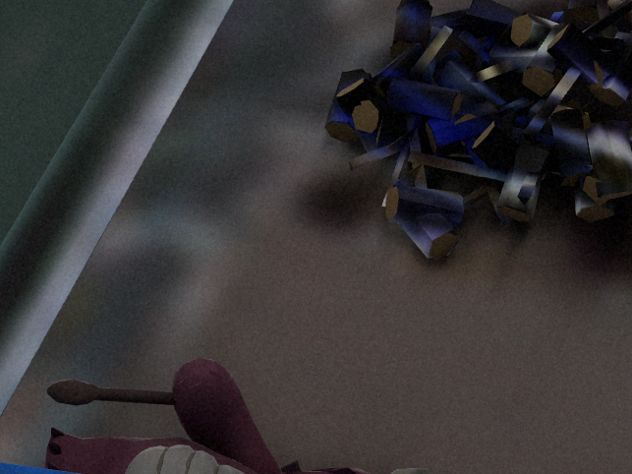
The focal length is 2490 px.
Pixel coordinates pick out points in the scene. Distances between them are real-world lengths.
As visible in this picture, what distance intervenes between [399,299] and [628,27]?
0.329 ft

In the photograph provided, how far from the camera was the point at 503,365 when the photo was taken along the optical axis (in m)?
0.550

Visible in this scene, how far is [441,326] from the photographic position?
560mm

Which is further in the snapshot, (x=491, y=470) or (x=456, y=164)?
(x=456, y=164)

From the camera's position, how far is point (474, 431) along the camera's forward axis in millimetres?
537

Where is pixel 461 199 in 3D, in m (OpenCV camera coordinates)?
(0.034, -0.009, 0.576)

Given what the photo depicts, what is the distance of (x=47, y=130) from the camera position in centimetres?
63.2

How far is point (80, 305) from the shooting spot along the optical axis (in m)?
0.577

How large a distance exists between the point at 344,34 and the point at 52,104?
7.7 cm

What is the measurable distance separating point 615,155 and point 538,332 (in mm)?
43

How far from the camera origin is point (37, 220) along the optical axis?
1.971ft

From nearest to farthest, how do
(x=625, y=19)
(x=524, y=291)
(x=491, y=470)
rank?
(x=491, y=470) → (x=524, y=291) → (x=625, y=19)

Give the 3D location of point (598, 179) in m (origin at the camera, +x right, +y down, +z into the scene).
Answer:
(0.063, -0.013, 0.557)

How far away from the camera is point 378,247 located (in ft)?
1.906

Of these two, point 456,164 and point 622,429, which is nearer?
point 622,429

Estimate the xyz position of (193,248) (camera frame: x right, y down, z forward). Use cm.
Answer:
(-2.9, 0.3, 58.7)

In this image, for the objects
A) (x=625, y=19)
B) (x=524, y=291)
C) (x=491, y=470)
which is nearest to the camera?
(x=491, y=470)

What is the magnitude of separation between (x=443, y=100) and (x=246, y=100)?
2.41 inches

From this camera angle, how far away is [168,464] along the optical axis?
486mm

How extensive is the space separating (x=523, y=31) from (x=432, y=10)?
0.049 meters

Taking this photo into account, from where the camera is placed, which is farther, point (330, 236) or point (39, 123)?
point (39, 123)

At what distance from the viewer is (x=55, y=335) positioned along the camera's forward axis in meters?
0.571

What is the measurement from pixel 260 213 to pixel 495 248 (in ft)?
0.190
